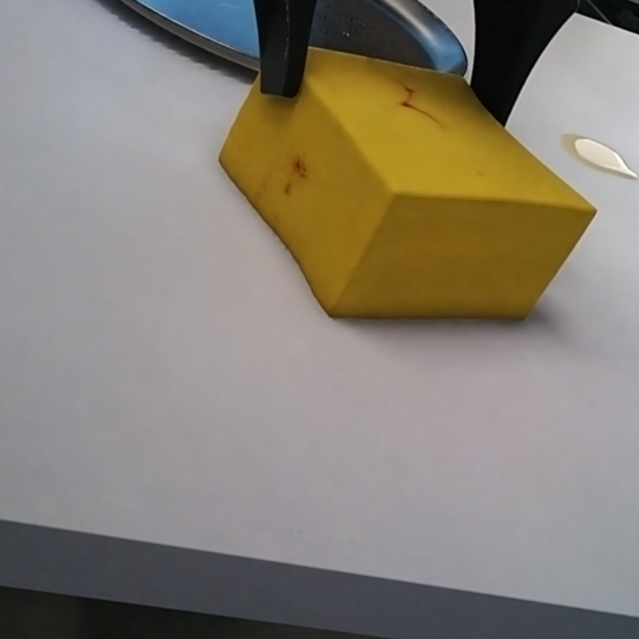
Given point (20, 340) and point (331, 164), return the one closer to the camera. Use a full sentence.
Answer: Of point (20, 340) and point (331, 164), nearest the camera position is point (20, 340).
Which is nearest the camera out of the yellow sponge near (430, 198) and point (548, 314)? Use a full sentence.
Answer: Comparing the yellow sponge near (430, 198) with point (548, 314), the nearer to the camera is the yellow sponge near (430, 198).
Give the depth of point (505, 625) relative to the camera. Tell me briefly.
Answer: The z-distance from the camera to point (505, 625) is 39.0 centimetres.
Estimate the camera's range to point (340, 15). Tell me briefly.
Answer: Measured from the camera, point (340, 15) is 78.7 centimetres away.
